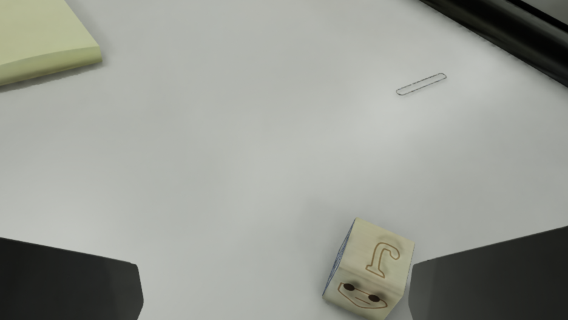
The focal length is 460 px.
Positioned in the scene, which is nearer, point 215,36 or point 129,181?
point 129,181

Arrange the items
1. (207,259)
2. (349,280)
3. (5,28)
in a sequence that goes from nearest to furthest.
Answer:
(349,280) < (207,259) < (5,28)

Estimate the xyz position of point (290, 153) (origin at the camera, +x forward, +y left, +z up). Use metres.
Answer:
(0.273, -0.004, 0.004)

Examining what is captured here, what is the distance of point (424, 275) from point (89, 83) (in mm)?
245

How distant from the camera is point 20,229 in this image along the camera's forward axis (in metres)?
0.209

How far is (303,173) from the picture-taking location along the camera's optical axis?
26.4 cm

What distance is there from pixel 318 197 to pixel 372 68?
140 millimetres

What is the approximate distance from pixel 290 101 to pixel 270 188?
77 mm

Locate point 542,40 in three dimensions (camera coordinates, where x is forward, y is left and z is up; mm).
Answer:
(389, -220, 102)

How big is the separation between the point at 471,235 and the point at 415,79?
0.141 metres

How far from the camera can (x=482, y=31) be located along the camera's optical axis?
41.5cm

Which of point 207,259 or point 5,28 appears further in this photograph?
point 5,28

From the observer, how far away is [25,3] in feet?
0.994

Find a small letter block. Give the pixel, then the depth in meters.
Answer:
(365, 291), 0.196 meters

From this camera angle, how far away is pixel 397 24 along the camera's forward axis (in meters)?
0.407

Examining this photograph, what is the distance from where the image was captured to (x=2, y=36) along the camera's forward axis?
0.276 metres

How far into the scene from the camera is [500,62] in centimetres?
39.7

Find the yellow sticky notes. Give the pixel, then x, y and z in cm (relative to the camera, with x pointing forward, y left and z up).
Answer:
[42, 24], at (29.1, 15.0, 8.4)

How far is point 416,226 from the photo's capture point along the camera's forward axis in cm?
25.3
